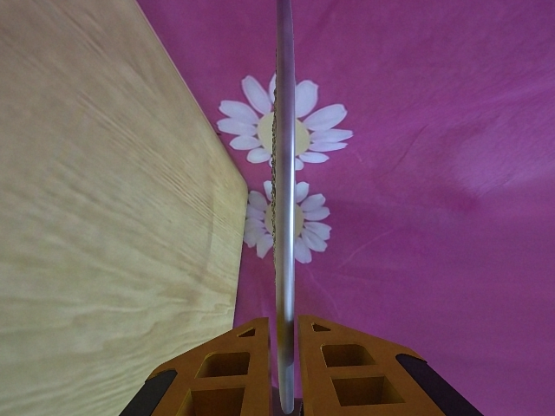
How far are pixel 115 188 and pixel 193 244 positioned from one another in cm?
13.3

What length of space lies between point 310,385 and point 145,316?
229 millimetres

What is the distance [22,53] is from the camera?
0.14 metres

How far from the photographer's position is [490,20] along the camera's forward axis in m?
0.20

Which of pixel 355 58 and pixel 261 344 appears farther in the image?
pixel 355 58

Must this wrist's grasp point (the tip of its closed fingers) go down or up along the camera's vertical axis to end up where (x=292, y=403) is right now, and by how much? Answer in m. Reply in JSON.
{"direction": "down", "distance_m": 0.039}

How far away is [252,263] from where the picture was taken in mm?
476

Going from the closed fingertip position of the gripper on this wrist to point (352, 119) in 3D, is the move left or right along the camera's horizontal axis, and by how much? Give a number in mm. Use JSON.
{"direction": "right", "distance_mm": 87}

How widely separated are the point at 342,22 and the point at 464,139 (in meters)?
0.24

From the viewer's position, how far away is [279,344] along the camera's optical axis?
8.0cm

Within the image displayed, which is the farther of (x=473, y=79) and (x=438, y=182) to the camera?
(x=438, y=182)

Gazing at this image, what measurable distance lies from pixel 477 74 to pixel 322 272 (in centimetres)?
34.1

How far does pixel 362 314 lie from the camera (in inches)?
16.16

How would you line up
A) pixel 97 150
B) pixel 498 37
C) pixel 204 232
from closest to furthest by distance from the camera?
pixel 97 150 < pixel 498 37 < pixel 204 232

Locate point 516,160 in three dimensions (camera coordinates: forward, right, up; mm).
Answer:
(347, 333, 66)

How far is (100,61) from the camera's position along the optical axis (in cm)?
18.3

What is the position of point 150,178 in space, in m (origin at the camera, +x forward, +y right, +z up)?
(0.235, -0.120, 0.027)

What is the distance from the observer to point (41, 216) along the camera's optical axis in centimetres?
14.4

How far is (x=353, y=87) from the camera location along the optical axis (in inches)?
10.45

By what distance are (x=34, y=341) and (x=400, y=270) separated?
451 mm

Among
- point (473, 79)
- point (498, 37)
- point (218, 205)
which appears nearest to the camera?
point (498, 37)

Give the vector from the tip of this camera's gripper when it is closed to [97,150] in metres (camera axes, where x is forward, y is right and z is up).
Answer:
(0.096, -0.132, 0.082)

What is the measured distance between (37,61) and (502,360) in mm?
592

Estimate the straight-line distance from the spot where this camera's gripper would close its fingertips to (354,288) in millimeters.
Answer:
381

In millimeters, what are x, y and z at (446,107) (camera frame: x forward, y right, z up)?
(277, 188, 112)

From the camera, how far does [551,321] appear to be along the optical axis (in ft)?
1.19

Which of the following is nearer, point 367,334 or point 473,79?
point 367,334
